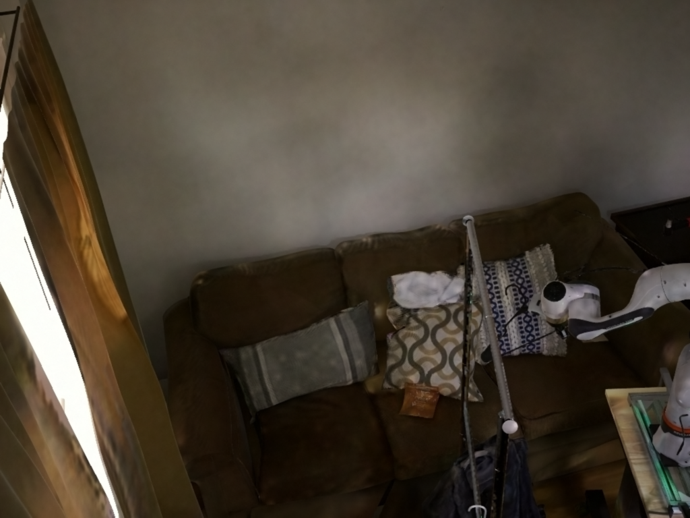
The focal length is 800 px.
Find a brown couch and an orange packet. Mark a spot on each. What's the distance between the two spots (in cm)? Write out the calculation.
Brown couch: pixel (327, 453), depth ≈ 316.3 cm
Orange packet: pixel (420, 405), depth ≈ 328.5 cm
Gap in the image plane ≈ 41.7 cm
Depth gap = 328.5 - 316.3 = 12.2 cm
Straight-line distance = sqrt(gap in the image plane^2 + depth gap^2) = sqrt(41.7^2 + 12.2^2) = 43.4 cm
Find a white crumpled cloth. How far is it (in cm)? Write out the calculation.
Position in the image: (409, 290)
Edge pixels: (425, 271), (426, 308)
Span in pixels = sqrt((426 - 425)^2 + (308 - 271)^2) = 37 px
Real span ≈ 15.9 cm
Distance = focal length * real span / span in pixels = 800 * 15.9 / 37 = 343.8 cm
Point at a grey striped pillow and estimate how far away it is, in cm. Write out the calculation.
Position in the image: (265, 378)
Edge pixels: (240, 385), (375, 339)
Span in pixels = sqrt((375 - 240)^2 + (385 - 339)^2) = 143 px
Real span ≈ 60.7 cm
Distance = focal length * real span / span in pixels = 800 * 60.7 / 143 = 339.6 cm
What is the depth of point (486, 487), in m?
2.79
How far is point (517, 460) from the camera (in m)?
2.81
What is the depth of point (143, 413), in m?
2.23
